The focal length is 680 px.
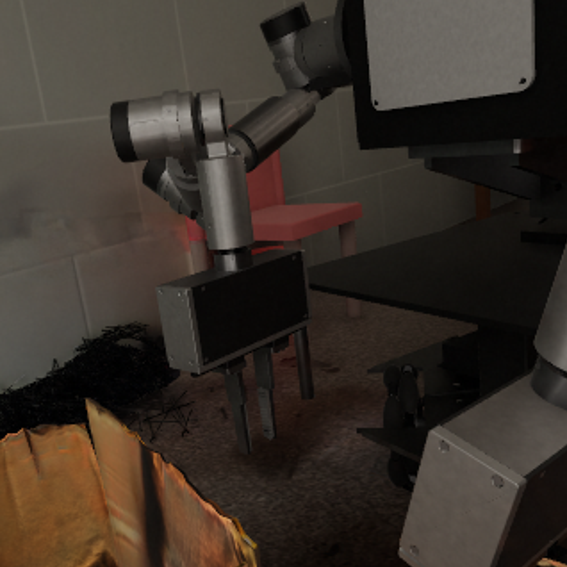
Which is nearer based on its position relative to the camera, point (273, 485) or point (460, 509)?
point (460, 509)

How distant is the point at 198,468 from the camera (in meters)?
1.116

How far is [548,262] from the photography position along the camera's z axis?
84.1 cm

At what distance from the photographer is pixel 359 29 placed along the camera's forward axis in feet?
2.720

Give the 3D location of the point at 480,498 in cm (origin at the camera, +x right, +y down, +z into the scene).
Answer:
(8.0, 8.8, 28.3)

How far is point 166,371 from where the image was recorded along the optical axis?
156.1cm

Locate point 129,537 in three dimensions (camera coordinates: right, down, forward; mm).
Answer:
(-141, 233, 605)

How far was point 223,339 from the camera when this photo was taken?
2.006 ft

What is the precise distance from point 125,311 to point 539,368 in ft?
4.781

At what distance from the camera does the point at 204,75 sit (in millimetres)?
1860

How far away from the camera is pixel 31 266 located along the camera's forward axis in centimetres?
148.0

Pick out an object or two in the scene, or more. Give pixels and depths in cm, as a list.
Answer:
- open cardboard box (24, 562): 60.5 cm

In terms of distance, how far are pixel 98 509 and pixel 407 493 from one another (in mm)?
499

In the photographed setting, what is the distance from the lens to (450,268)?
0.876 m

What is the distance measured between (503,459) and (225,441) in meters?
0.967

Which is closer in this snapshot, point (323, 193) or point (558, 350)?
point (558, 350)

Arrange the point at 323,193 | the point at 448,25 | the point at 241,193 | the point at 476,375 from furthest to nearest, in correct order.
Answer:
the point at 323,193 → the point at 476,375 → the point at 448,25 → the point at 241,193

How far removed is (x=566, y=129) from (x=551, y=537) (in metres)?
0.421
